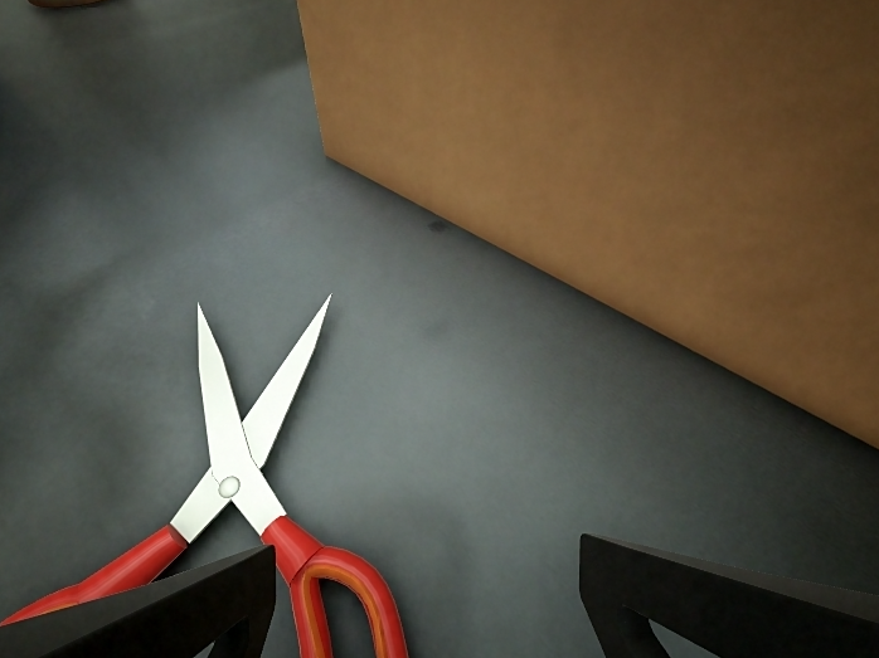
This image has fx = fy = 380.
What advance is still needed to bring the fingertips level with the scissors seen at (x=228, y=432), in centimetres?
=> 5.0cm
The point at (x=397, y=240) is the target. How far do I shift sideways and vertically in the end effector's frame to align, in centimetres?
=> left 0.8cm, up 9.9cm
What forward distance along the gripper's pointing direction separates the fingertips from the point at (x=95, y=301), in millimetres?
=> 97mm
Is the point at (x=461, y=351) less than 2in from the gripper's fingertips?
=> no
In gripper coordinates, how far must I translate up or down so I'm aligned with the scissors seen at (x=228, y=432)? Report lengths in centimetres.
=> up 1.7cm
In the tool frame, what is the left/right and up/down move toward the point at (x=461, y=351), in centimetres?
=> right 2.0cm, up 4.3cm
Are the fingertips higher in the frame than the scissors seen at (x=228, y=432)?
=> no
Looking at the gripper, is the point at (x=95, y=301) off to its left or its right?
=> left
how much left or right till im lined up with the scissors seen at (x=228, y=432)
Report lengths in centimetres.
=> left 6.7cm
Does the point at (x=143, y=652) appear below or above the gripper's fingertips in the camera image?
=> below
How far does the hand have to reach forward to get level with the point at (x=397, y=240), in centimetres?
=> 12.1cm
